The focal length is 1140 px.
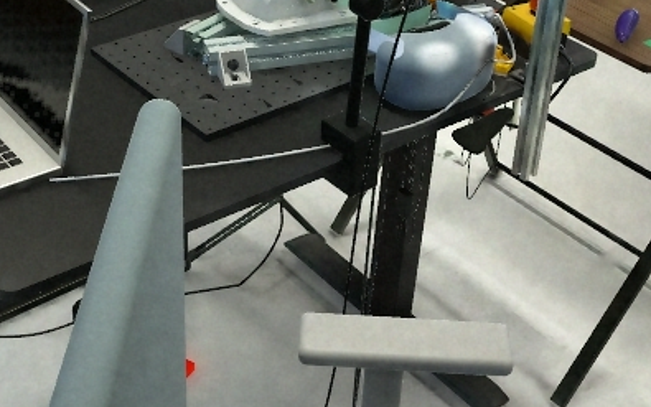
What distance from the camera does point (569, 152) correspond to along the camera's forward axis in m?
2.91

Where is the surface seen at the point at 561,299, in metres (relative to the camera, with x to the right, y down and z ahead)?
(0.499, 0.202, 2.423)

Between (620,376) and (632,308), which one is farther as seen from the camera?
(632,308)

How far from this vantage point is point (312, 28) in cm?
163.9

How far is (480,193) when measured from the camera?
2731mm

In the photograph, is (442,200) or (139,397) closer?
(139,397)

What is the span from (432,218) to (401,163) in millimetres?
609

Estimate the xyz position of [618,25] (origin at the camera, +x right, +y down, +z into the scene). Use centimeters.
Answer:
(47.8, -29.0, 185.9)

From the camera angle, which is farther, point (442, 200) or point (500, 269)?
point (442, 200)

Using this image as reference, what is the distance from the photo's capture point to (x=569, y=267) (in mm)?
2513

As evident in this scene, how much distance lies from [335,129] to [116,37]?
44.4 centimetres

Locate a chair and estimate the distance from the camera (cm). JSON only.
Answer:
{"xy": [132, 356], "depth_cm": 83.4}

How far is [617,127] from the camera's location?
3021 mm

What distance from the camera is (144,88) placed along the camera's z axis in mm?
1587

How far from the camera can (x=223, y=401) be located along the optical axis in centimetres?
212.1

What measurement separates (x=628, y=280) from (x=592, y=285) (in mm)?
359

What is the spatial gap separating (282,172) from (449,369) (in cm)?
35.3

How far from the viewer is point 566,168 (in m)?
2.84
